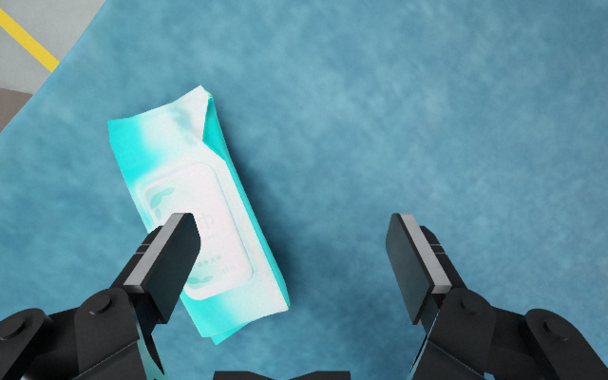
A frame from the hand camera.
1. Between point (487, 131) and point (64, 357), what's closest to the camera?
(A) point (487, 131) (B) point (64, 357)
B
2. For this image, determine the depth of point (311, 166).
(A) 3.9 cm (B) 23.2 cm (C) 12.7 cm (D) 7.0 cm
B
3. Can you tell how far point (264, 191) is from the camera?
(A) 23.5 cm (B) 47.9 cm (C) 11.5 cm
A
4. Estimate how far from the lens point (593, 209) is.
(A) 24.2 cm (B) 40.6 cm
A
